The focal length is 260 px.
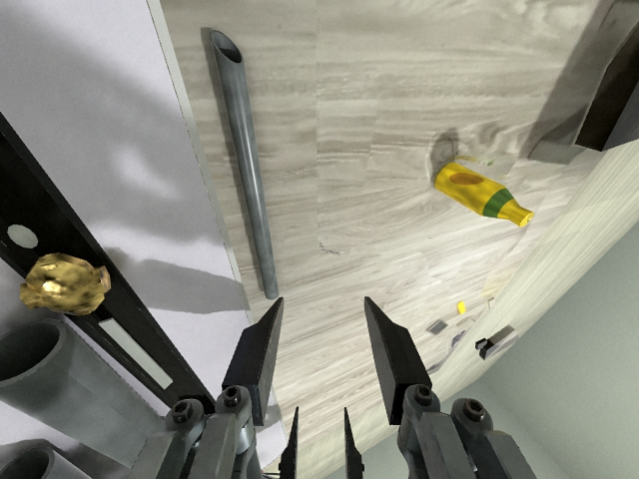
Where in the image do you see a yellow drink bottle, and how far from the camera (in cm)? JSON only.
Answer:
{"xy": [469, 192], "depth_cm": 45.0}

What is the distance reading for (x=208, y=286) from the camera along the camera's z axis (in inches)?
4.35

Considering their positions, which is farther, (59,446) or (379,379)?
(59,446)

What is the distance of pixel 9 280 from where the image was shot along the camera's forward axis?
7.6cm

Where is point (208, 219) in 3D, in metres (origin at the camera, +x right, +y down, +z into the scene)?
(-0.040, -0.007, 0.092)

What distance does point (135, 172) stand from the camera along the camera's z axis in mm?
74

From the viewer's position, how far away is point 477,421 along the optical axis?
71 mm

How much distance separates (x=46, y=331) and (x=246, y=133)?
0.808ft

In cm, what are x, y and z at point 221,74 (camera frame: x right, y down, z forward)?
(-9.5, -15.9, 24.9)

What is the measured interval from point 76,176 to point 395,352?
0.369 feet

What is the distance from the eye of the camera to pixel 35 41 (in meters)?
0.053

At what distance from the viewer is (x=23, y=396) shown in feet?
0.247

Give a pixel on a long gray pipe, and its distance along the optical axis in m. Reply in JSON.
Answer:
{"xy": [234, 60], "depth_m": 0.260}

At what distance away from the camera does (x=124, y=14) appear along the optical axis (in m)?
0.056

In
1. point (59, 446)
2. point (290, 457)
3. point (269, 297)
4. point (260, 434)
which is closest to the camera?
point (59, 446)

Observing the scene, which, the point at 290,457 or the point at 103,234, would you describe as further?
the point at 290,457

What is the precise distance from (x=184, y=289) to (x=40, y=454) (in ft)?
0.365

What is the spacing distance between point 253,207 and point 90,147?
28.0cm

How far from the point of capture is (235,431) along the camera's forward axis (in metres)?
0.068
